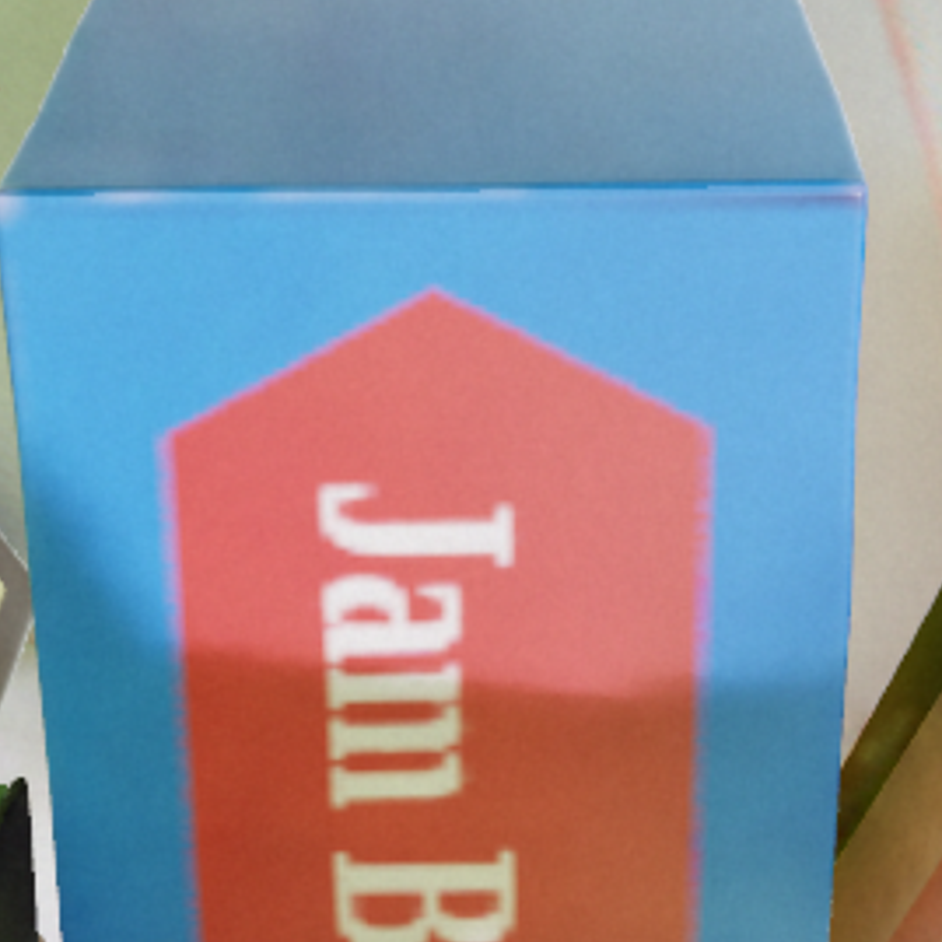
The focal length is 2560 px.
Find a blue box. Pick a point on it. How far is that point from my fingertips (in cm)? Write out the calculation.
Where the fingertips would meet: at (518, 886), depth ≈ 19.7 cm
Blue box: at (390, 250), depth ≈ 14.8 cm
Ahead = object depth - fingertip depth = 14.8 - 19.7 = -4.9 cm
Right of the fingertips ≈ -0.8 cm
Down from the fingertips ≈ -4.7 cm
Total distance = sqrt(ahead^2 + right^2 + down^2) = sqrt((-4.9)^2 + (-0.8)^2 + (-4.7)^2) = 6.8 cm
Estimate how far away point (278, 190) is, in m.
0.147
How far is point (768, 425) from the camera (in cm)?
15.3
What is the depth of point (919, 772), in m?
0.412
